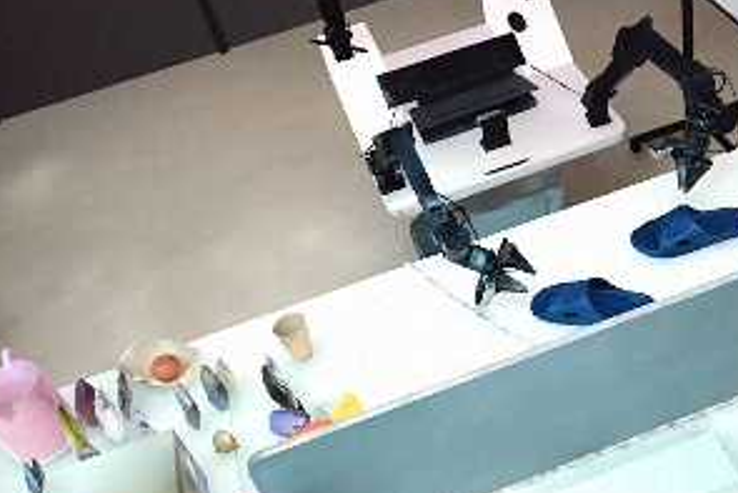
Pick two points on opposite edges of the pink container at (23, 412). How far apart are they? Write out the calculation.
Actual span ~ 16.6 cm
Edges: (0, 444), (49, 378)
Apparent span = sqrt((49 - 0)**2 + (444 - 378)**2) = 82 px
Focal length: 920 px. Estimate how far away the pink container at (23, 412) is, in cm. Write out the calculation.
Distance from the camera = focal length * actual span / apparent span = 920 * 16.6 / 82 = 186.2 cm
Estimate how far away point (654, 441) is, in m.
1.77
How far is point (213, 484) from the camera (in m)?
1.87
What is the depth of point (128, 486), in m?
1.68
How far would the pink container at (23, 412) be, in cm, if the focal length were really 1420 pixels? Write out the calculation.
Distance from the camera = focal length * actual span / apparent span = 1420 * 16.6 / 82 = 287.5 cm
